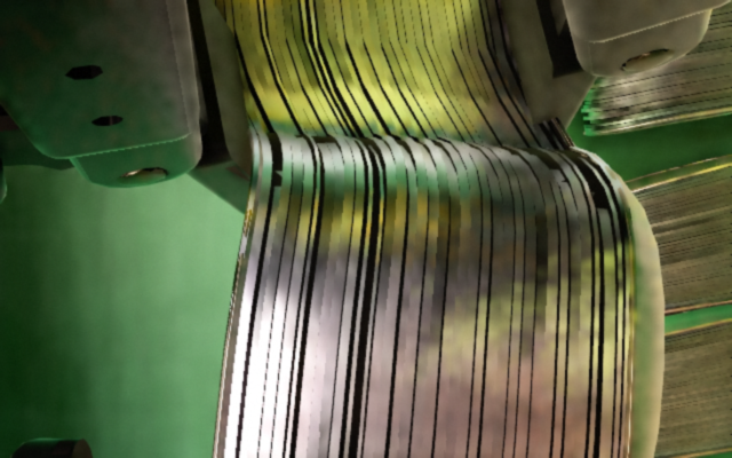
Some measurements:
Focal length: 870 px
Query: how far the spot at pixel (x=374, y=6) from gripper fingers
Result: The straight-line distance between the gripper tips and the spot at pixel (x=374, y=6) is 5.6 cm.
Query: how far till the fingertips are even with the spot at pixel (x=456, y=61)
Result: The remaining forward travel before the fingers are even with the spot at pixel (x=456, y=61) is 4.0 cm.
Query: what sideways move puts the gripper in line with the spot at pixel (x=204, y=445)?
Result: The lateral shift required before the jaws line up with the spot at pixel (x=204, y=445) is 5.4 cm left.
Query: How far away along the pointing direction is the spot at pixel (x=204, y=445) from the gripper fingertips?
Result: Depth-wise, along the approach, the spot at pixel (x=204, y=445) lies in front of the fingers by 10.4 cm.
